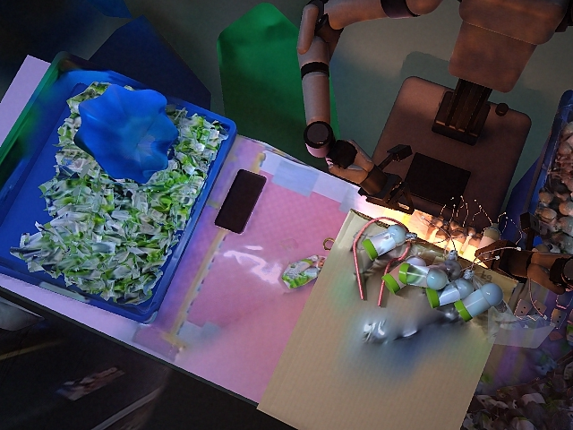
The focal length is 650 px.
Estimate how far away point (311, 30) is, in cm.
143.9
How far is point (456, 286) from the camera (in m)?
1.082
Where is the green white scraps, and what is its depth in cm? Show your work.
Location: (142, 246)
Opposite edges: (138, 245), (158, 252)
Size in the image = √((158 − 138)² + (252 − 245)²) = 21 px
True size ≈ 5.4 cm
Distance from the camera = focal length × true size ÷ size in the image = 650 × 5.4 ÷ 21 = 167.1 cm
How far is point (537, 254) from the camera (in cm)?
134.5
